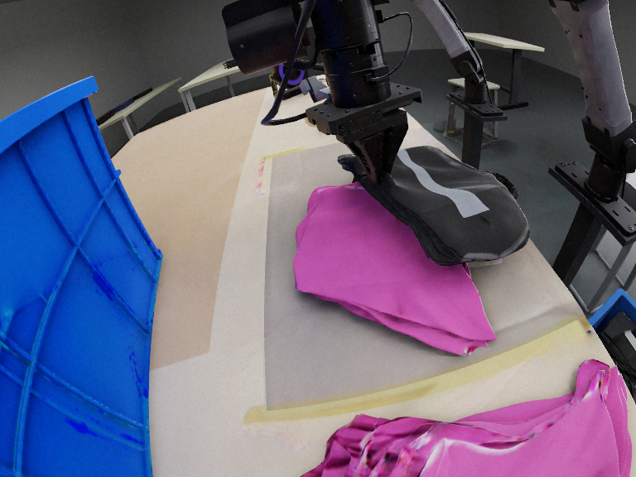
Which of the spot at (455,397) or the black fabric pouch at pixel (626,339) is the shorter distance from the camera?
The spot at (455,397).
What's the camera's distance to the spot at (462,64), in cm? No need to be exact.
59 cm.
Is it more than 20 cm from the camera to the spot at (172,320)?
Yes.
How much distance lies between the spot at (462,64) and the spot at (292,0), point to point, in cm? No need to be exact.
61 cm.
Would the spot at (306,349) be more than 60 cm from the camera in this shot?
No.
What's the distance from my viewpoint to the spot at (233,466), in cm? No need to be exact.
21 cm.
